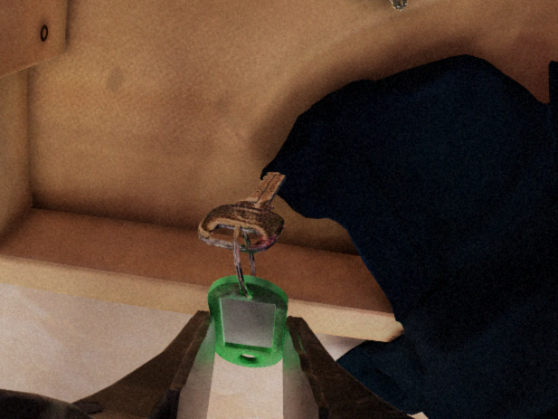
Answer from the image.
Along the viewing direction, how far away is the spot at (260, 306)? It's 13.0cm away.
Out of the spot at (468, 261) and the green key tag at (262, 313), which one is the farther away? I think the spot at (468, 261).
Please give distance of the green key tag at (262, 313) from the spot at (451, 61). Somewhere around 12.4cm.
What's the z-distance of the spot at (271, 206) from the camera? Approximately 15.2cm.
